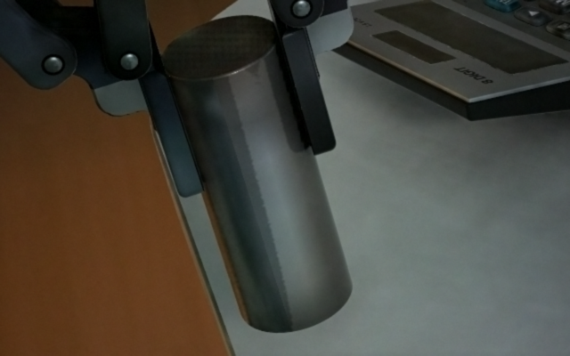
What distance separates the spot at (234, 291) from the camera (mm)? Approx. 596 millimetres
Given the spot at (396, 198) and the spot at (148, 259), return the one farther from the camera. The spot at (148, 259)
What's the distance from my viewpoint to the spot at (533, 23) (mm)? Approx. 727 millimetres
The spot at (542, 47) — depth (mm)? Approx. 709 millimetres
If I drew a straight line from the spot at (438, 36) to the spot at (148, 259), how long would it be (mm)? Approx. 1419 millimetres
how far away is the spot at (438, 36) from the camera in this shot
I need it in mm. Approx. 722 millimetres
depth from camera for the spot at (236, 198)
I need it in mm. Approx. 570 millimetres
